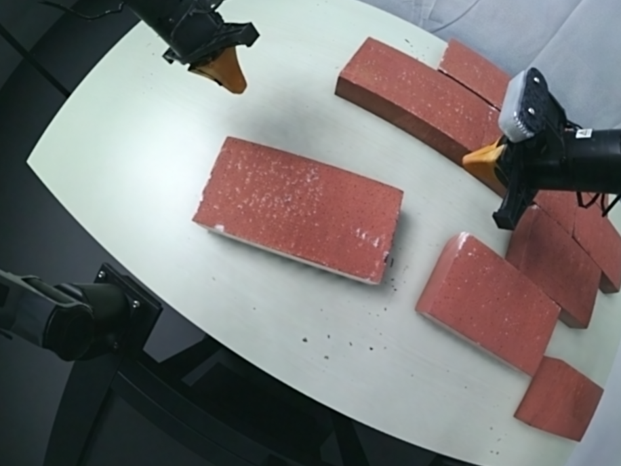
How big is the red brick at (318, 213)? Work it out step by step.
Actual size ≈ 23.5 cm
Edges: (208, 177), (392, 238)
Size in the image = √((392 - 208)² + (238 - 177)²) = 194 px
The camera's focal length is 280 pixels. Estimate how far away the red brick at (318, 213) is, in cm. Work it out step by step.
Depth = focal length × actual size / size in the image = 280 × 23.5 / 194 = 33.9 cm
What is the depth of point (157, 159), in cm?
40.0
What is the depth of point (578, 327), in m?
0.301
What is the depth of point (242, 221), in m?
0.326
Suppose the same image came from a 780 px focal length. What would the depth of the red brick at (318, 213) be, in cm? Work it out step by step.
Depth = focal length × actual size / size in the image = 780 × 23.5 / 194 = 94.5 cm
